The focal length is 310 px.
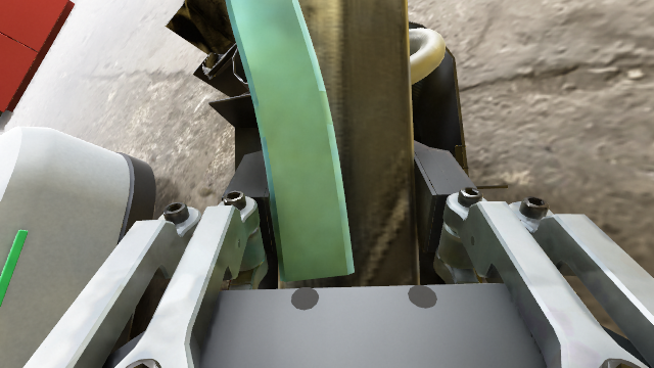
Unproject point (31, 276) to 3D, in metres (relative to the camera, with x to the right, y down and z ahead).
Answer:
(-0.385, 0.120, 0.406)

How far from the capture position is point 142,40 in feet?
3.523

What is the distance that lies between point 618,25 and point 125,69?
126.3cm

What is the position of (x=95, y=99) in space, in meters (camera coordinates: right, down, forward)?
(-0.844, -0.307, 1.137)

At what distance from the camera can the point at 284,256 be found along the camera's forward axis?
82mm

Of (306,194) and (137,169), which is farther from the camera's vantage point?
(137,169)

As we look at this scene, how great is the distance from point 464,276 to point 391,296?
3.5 cm

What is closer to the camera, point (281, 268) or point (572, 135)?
point (281, 268)

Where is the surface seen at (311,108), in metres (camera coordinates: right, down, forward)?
(-0.004, -0.020, 0.083)

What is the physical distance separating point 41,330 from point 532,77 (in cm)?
66.0

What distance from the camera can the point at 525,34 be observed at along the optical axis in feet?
1.130

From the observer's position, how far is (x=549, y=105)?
0.307 metres

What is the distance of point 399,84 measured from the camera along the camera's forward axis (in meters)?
0.099

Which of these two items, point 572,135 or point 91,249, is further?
point 91,249

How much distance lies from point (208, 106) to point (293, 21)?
0.651 metres

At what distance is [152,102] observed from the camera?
0.847 m

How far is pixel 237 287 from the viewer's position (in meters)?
0.076

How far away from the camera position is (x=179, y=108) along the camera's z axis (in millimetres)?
750

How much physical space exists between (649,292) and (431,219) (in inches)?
1.77

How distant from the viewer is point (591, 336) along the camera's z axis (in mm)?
38

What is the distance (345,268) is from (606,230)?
0.281 metres

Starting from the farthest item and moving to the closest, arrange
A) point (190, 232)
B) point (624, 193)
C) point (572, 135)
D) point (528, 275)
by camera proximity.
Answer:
point (572, 135) > point (624, 193) > point (190, 232) > point (528, 275)

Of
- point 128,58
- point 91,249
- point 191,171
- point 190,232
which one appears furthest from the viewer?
point 128,58
